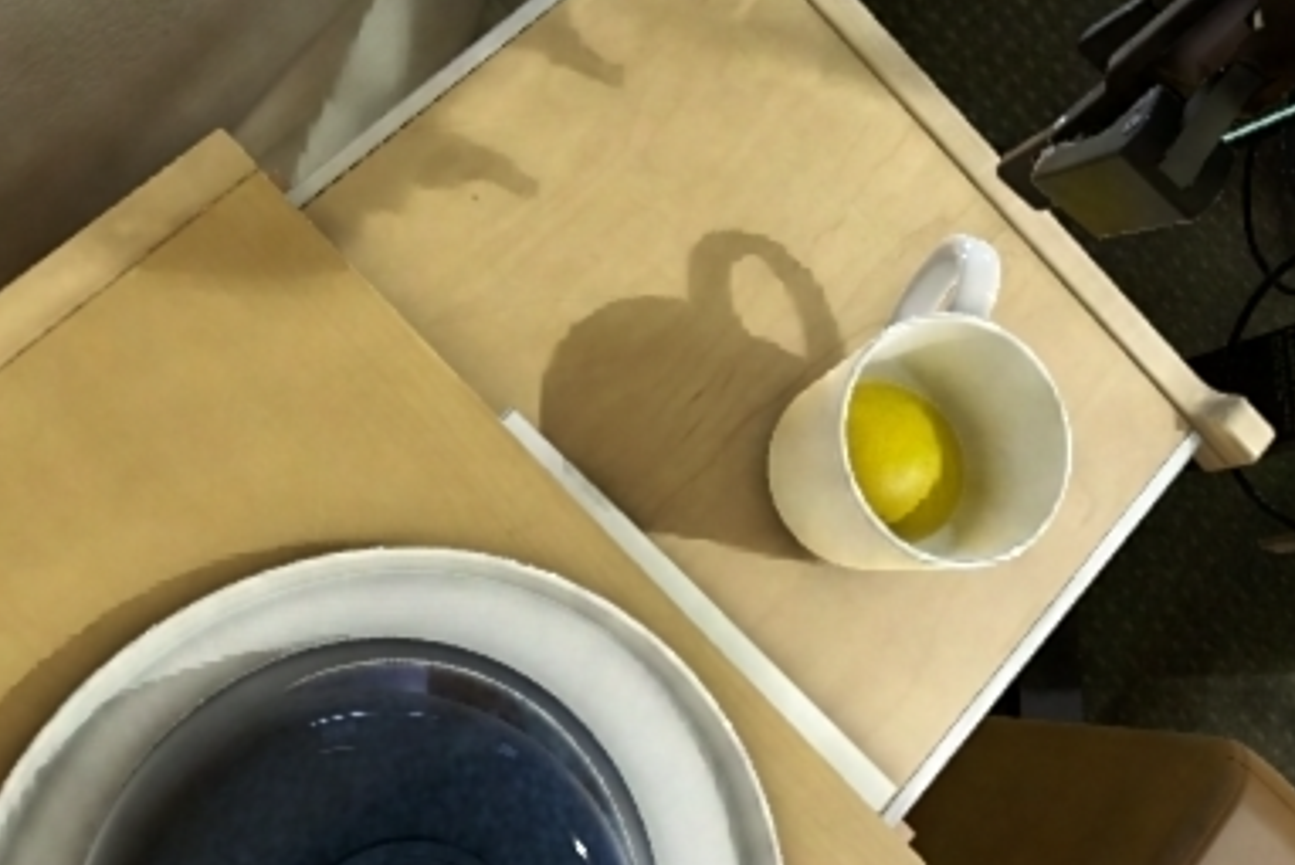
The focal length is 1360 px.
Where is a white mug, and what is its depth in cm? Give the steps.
Position in the image: (974, 391)
Endpoints: (830, 562), (1026, 347)
Span in the image = √((1026 − 830)² + (562 − 347)²) = 291 px
Physical span ≈ 11.2 cm
Depth = focal length × physical span ÷ span in the image = 1360 × 11.2 ÷ 291 = 52.3 cm
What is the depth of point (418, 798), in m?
0.39
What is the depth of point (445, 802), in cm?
39.3
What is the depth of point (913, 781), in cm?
55.7
